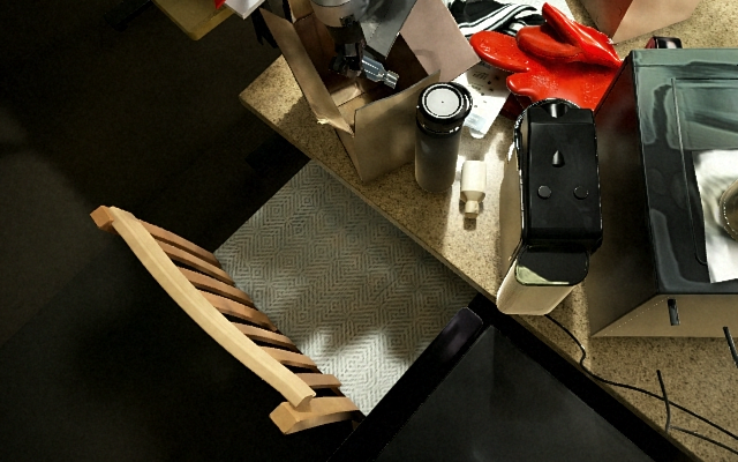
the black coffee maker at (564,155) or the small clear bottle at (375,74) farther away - the small clear bottle
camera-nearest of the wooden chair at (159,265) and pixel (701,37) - the wooden chair at (159,265)
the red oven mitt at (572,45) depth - 40.7 inches
